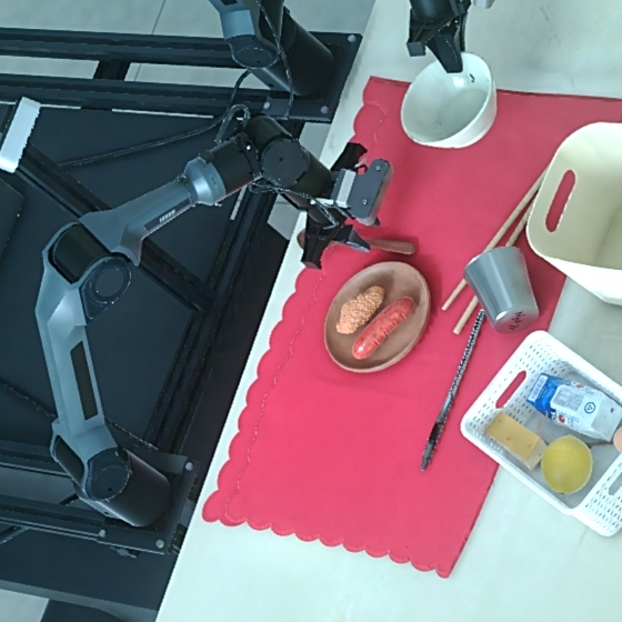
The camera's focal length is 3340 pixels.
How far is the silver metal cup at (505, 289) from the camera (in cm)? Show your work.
Physical size: about 10.2 cm
Edges: (486, 251), (525, 328)
Size in pixels = sqrt((525 - 486)^2 + (328 - 251)^2) = 86 px
Distance from the camera = focal length * physical size / size in pixels = 3340 * 10.2 / 86 = 396.1 cm
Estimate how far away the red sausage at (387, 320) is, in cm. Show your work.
Physical size: about 9.7 cm
Edges: (354, 355), (410, 297)
Size in pixels = sqrt((410 - 354)^2 + (355 - 297)^2) = 81 px
Distance from the camera = focal length * physical size / size in pixels = 3340 * 9.7 / 81 = 400.0 cm
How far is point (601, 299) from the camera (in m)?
3.899
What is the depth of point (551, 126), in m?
4.055
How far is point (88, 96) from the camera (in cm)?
453.3
